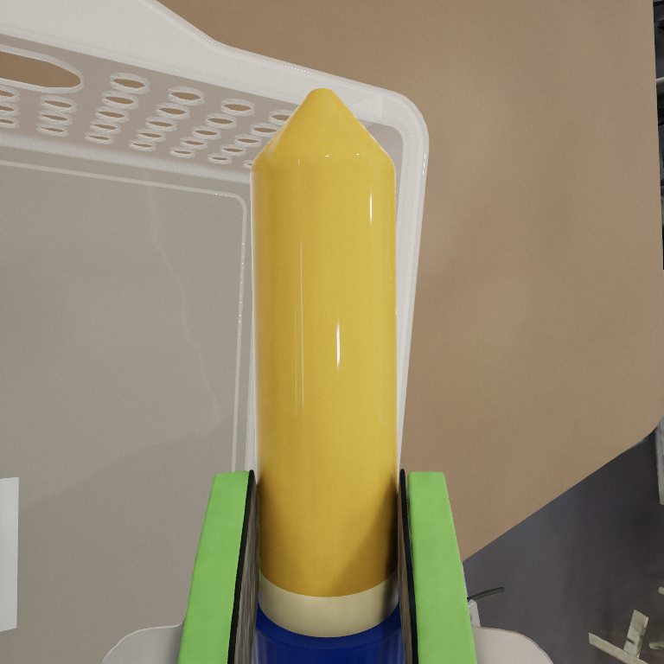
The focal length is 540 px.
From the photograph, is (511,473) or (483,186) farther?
(511,473)

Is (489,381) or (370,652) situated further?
(489,381)

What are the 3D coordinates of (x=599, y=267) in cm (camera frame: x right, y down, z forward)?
(15.3, -3.7, 30.7)

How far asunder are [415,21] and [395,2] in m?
0.012

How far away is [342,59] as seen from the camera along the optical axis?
20.8 cm

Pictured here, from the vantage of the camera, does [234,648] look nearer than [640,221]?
Yes

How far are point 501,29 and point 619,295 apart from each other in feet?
0.548

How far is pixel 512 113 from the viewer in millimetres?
257

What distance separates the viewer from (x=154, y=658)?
0.249 ft

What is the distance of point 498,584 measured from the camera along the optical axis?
1.699 m

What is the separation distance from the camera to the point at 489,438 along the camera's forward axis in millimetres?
280

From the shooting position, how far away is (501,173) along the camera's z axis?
25.8cm

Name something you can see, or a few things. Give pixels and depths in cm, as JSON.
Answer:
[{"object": "test tube", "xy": [346, 348], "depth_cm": 9.0}]

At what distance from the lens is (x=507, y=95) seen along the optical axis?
25.4 centimetres

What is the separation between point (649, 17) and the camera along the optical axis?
29.9cm

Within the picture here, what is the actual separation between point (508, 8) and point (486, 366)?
16.8 cm

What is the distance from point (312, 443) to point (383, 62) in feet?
0.596

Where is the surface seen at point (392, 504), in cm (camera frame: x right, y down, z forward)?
(1.1, 3.2, 10.0)
